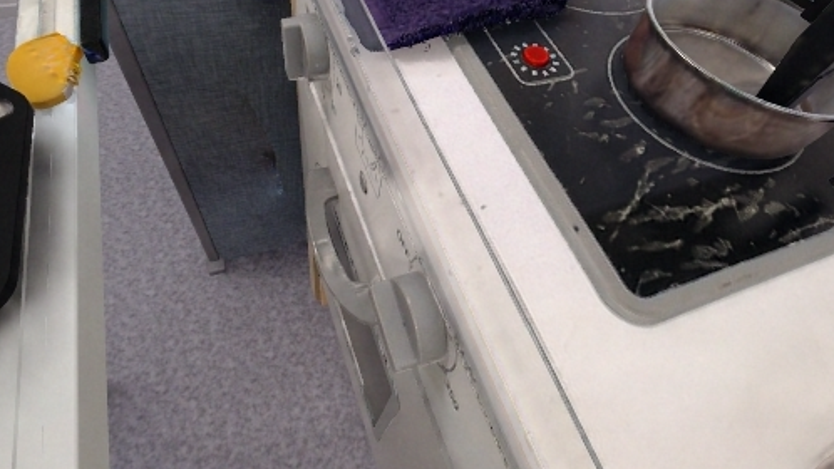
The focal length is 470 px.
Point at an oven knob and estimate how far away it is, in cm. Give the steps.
Location: (305, 46)
Edge pixels: (302, 13), (309, 81)
Apparent size = √((309 − 302)² + (81 − 13)²) = 68 px
Real size ≈ 3.9 cm
Distance = focal length × real size ÷ apparent size = 470 × 3.9 ÷ 68 = 27.0 cm
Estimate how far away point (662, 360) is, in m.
0.15
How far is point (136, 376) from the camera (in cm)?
70.7
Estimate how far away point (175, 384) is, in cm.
70.8
